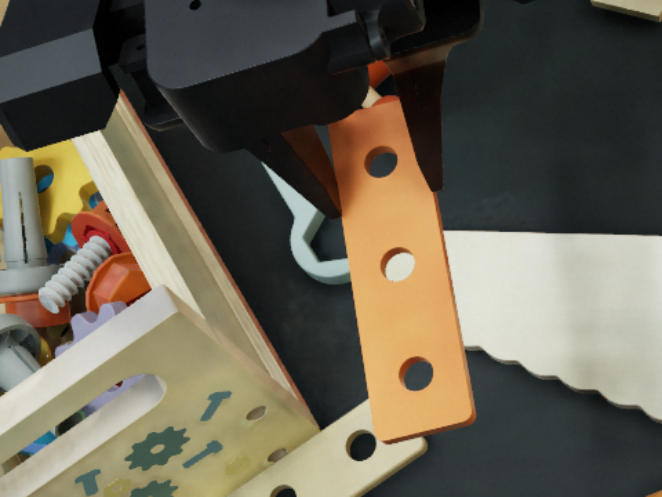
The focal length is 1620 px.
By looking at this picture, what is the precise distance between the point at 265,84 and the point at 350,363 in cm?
24.9

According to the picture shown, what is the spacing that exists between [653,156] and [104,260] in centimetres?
22.0

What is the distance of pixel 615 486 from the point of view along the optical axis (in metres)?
0.570

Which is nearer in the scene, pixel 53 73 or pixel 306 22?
pixel 306 22

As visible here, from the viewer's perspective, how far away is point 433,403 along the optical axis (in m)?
0.488

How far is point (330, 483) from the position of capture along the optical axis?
0.601m

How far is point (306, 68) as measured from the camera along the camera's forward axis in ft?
1.269

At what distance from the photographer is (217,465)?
595 millimetres

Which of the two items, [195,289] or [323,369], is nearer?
[195,289]

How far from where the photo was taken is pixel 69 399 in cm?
51.8

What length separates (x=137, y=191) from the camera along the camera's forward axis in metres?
0.610

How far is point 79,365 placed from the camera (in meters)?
0.514

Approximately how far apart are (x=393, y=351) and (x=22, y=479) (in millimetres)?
144

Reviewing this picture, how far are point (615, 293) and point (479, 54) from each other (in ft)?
0.408

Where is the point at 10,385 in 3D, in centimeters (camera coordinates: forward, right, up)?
(61.5, -12.3, -5.2)

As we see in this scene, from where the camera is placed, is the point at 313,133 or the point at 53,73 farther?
the point at 313,133

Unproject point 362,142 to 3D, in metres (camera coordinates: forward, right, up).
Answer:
(0.524, 0.010, 0.034)

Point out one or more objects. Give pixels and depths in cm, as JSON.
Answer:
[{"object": "grey screw", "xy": [7, 282], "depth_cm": 64.3}, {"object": "orange strip", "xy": [389, 315], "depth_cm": 50.2}, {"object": "saw", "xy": [630, 345], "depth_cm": 58.2}]
